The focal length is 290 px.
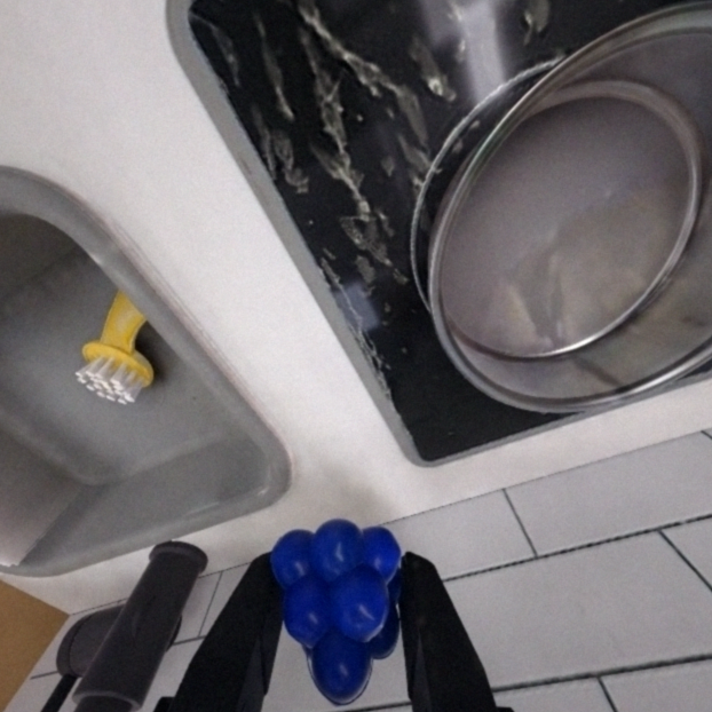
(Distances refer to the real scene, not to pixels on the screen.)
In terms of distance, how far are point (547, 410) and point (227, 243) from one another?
0.125 meters

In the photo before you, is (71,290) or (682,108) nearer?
(682,108)

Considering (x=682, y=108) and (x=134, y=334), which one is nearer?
(x=682, y=108)

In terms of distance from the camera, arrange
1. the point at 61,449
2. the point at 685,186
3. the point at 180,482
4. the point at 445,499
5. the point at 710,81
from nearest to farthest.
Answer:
the point at 710,81, the point at 685,186, the point at 445,499, the point at 180,482, the point at 61,449

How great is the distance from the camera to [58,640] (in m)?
0.225

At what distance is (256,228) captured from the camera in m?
0.103

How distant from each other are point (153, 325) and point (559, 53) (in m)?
0.156

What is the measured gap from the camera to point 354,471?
0.160 metres

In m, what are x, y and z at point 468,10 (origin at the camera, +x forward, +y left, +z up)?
(0.075, -0.029, 0.089)

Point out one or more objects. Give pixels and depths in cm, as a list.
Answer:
- blue grapes (319, 568): 8.9 cm
- yellow brush (124, 325): 17.6 cm

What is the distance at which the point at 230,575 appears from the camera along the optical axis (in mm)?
202

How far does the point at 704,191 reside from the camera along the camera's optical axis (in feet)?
0.294

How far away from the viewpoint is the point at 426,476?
0.531ft

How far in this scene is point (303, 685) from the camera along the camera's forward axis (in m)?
0.135

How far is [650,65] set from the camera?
7.1 cm

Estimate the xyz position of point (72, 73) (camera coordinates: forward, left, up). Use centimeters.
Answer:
(8.5, 8.1, 8.1)

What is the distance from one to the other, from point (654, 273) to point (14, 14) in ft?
0.687

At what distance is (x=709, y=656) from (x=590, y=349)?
10.4 centimetres
